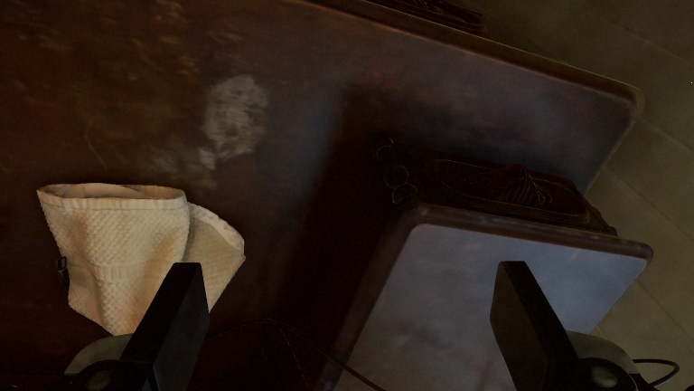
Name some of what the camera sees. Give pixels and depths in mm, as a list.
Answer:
- black cable (258,369): 589 mm

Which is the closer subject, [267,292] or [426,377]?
[426,377]

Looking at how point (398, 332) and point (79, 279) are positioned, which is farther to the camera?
point (79, 279)

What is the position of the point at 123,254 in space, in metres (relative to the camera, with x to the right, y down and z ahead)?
(-0.189, 0.050, 0.423)

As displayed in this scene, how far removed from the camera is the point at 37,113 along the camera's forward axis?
380 mm

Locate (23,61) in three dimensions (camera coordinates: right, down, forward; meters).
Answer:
(-0.232, -0.095, 0.357)

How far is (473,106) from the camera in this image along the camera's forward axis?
1.459 ft

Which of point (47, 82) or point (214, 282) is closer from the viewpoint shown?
point (47, 82)

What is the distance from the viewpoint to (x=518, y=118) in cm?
46.0

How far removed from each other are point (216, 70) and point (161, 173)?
0.106 m

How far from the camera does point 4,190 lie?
411 millimetres

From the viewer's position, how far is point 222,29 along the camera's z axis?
0.369 m

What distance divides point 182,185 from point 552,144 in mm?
349

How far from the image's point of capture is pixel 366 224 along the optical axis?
43.7cm

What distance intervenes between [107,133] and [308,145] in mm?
162

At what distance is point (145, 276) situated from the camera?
1.445ft

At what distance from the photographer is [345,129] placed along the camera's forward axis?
0.435 metres

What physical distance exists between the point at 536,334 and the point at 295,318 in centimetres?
47.6
